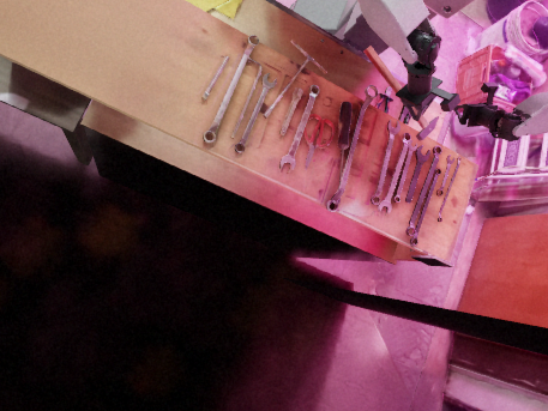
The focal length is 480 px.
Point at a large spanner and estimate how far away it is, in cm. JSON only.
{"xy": [300, 130], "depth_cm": 120.0}
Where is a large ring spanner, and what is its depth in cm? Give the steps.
Pixel: (215, 126)
Edges: (206, 143), (255, 36)
Span in pixels = sqrt((255 - 206)**2 + (143 - 36)**2) = 118 px
Actual span ~ 29.8 cm
Depth = focal length * actual span / span in pixels = 480 * 29.8 / 118 = 121.2 cm
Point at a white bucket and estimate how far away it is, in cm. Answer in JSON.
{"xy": [518, 29], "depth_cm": 274.1}
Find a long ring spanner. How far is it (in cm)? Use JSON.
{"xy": [356, 132], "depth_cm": 125.5}
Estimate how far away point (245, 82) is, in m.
1.171
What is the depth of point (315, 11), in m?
2.254
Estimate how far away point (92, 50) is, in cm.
104.8
